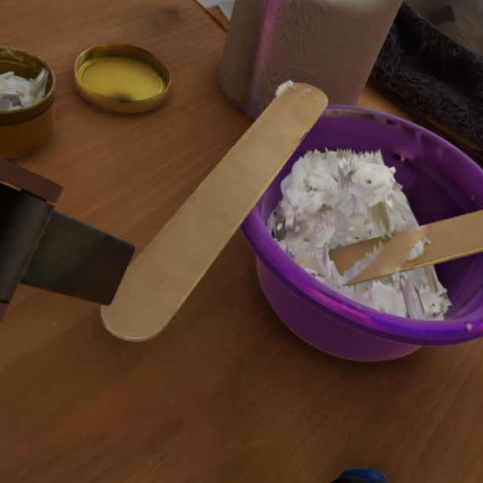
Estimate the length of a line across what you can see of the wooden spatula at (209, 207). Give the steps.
Actual span: about 2.8 cm
Opposite edges: (191, 193), (237, 228)
Span in the image = sqrt((237 - 191)^2 + (228 - 193)^2) = 58 px
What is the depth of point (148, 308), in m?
0.248
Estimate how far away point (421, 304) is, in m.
0.324
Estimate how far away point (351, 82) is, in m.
0.429
